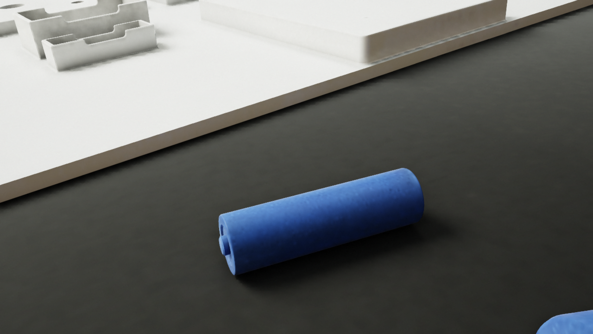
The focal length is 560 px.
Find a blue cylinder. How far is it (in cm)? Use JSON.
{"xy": [263, 242], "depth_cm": 12.7}
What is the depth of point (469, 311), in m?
0.118
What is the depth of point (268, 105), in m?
0.223
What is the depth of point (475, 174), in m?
0.170
